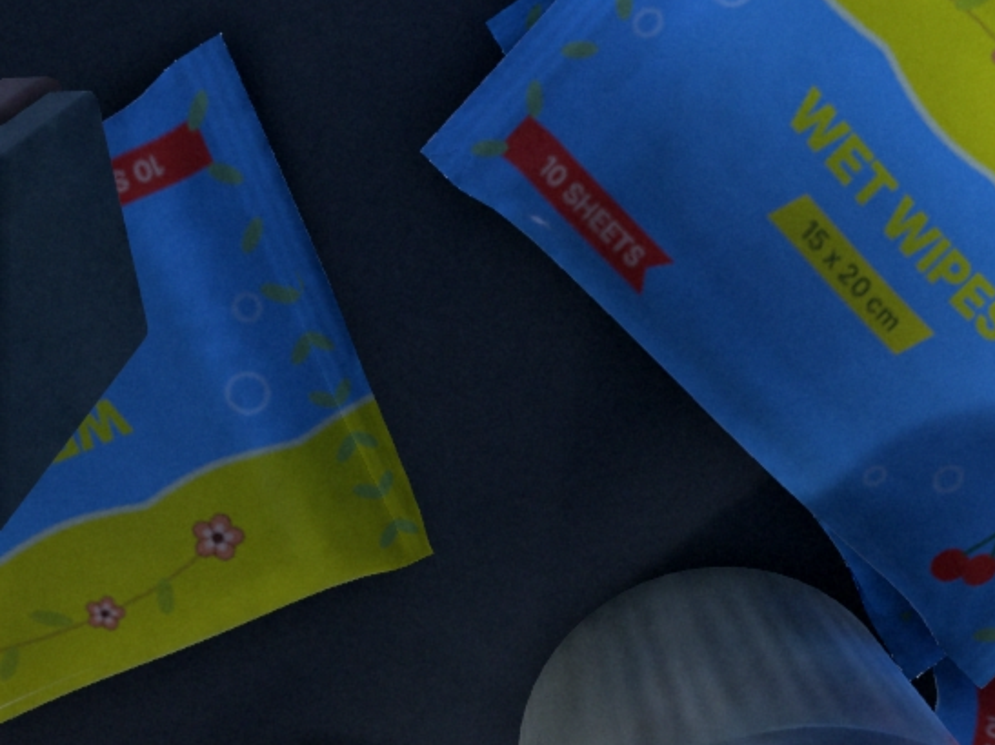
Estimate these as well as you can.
1. How far is the spot at pixel (28,17) beyond where the jaws currently end, along the gripper axis?
Around 101 mm forward.
2. How far apart are the fingertips and the spot at pixel (188,148)?
The fingertips are 118 mm from the spot at pixel (188,148).
3. Find the left/right offset of the spot at pixel (28,17) relative to the tips of the gripper.
I'd say 94 mm to the left.
